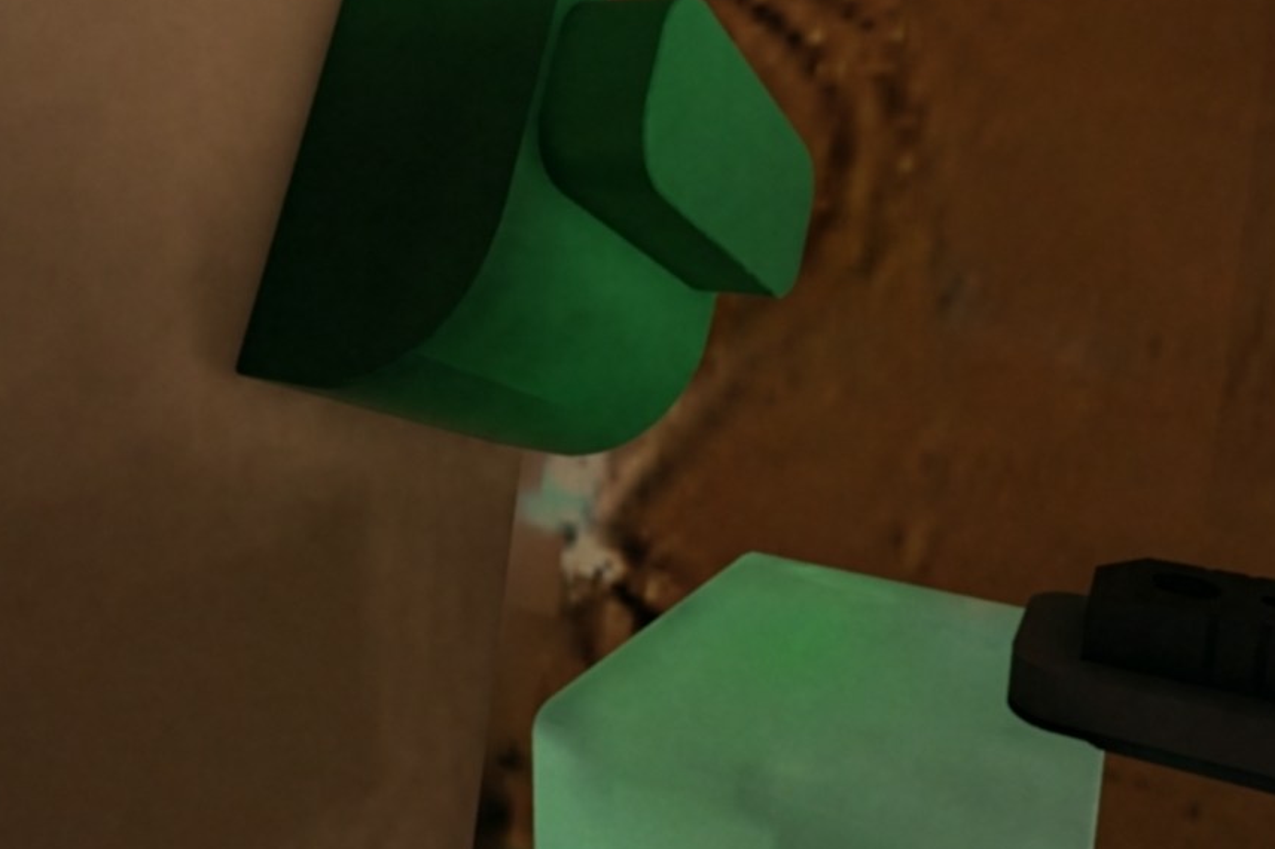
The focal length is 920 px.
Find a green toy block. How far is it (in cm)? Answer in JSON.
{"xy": [475, 130], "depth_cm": 12.1}
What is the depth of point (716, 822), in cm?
8.1
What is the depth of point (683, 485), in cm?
18.1
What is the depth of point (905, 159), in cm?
16.7
